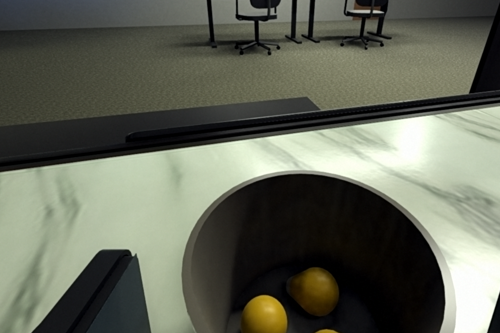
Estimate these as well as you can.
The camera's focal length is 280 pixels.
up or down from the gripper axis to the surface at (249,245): down
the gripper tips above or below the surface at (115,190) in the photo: below
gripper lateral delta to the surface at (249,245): left 0.019 meters
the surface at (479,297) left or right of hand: right
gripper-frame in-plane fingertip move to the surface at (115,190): left 0.097 meters, then down 0.022 meters
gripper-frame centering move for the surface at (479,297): right 0.064 meters, then down 0.032 meters
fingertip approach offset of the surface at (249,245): 0.020 meters
